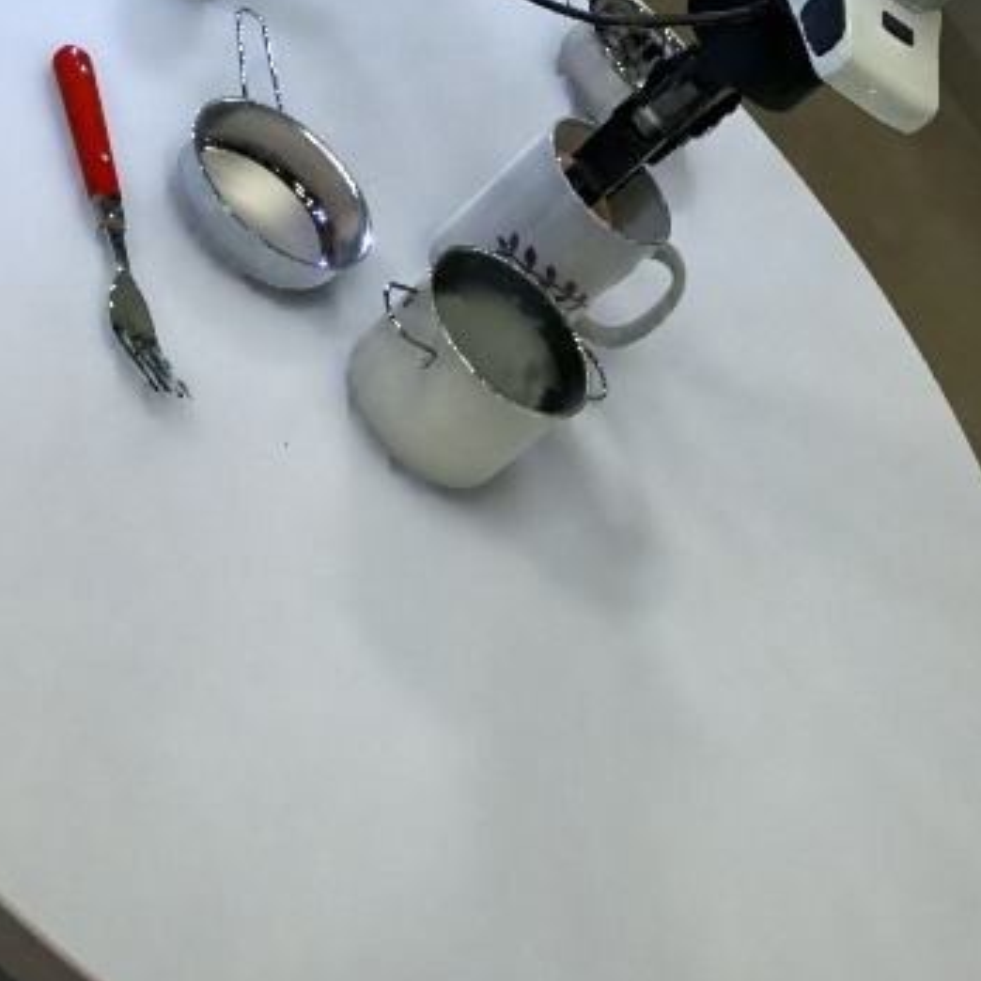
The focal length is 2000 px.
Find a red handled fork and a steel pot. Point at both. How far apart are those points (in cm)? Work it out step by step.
Red handled fork: pixel (105, 193), depth ≈ 85.5 cm
Steel pot: pixel (446, 379), depth ≈ 88.4 cm
Gap across the image ≈ 16.2 cm
Depth gap = 88.4 − 85.5 = 2.9 cm
Straight-line distance = √(gap across the image² + depth gap²) = √(16.2² + 2.9²) = 16.5 cm
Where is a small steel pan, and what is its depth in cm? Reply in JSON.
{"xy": [283, 215], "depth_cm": 95.6}
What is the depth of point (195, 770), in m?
0.730
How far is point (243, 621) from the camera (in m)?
0.789
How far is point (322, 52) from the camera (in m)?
1.064
